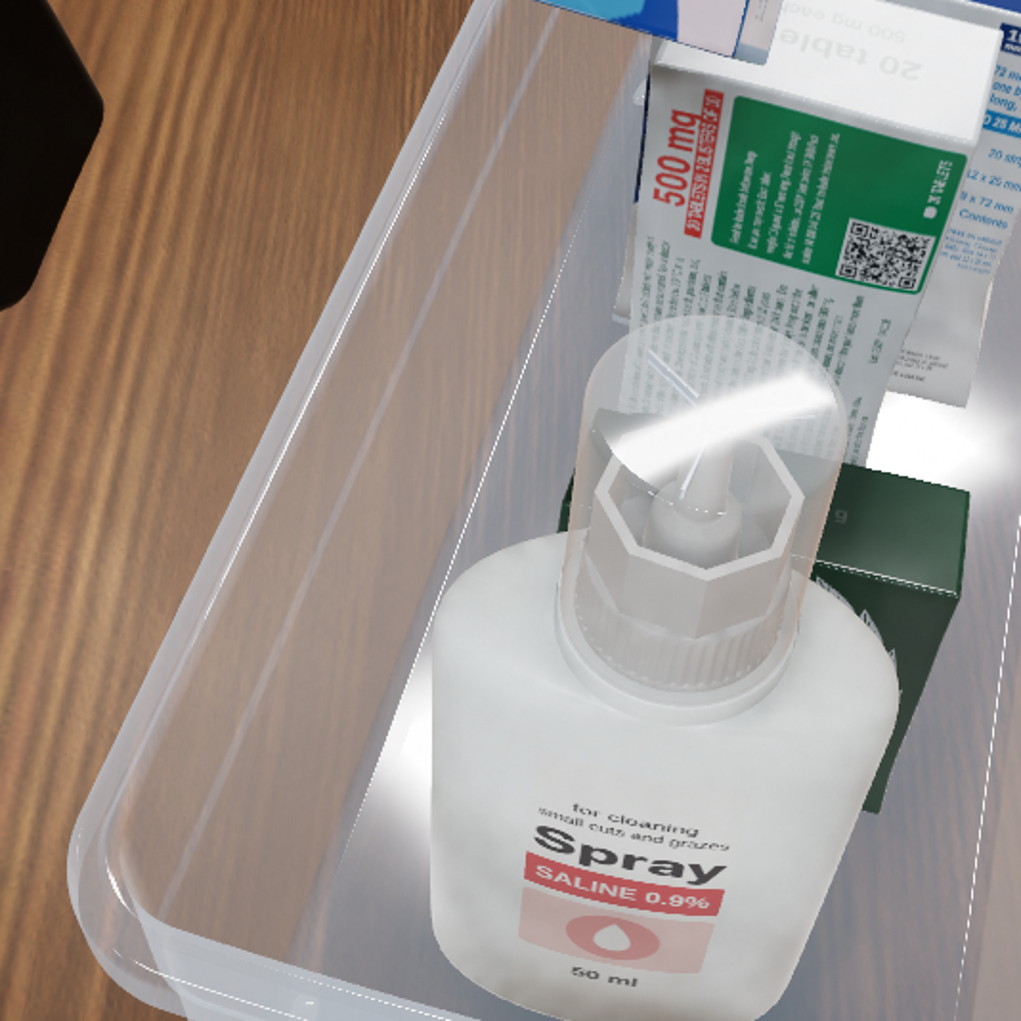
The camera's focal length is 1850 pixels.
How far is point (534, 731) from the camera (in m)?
0.23
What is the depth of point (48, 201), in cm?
11.4
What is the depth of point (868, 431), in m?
0.34
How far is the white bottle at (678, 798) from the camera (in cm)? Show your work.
Actual span ≈ 5.8 cm
Edge pixels: (432, 750), (850, 832)
Apparent span = sqrt((850 - 432)^2 + (832 - 750)^2) = 426 px
Distance = focal length * actual span / apparent span = 1850 * 5.8 / 426 = 25.2 cm
